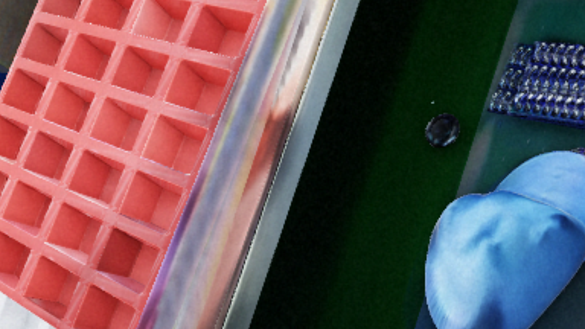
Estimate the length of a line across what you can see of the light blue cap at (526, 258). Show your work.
Actual size ≈ 16.9 cm
Edge pixels: (464, 196), (560, 292)
Size in the image = √((560 − 464)² + (292 − 196)²) = 136 px
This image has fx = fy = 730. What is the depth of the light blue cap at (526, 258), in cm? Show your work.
Distance = focal length × actual size ÷ size in the image = 730 × 16.9 ÷ 136 = 90.7 cm
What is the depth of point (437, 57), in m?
1.133
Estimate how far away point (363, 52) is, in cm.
120.9
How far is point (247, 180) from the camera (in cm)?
68.8
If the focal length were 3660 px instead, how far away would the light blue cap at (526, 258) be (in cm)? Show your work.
Distance = focal length × actual size ÷ size in the image = 3660 × 16.9 ÷ 136 = 454.8 cm
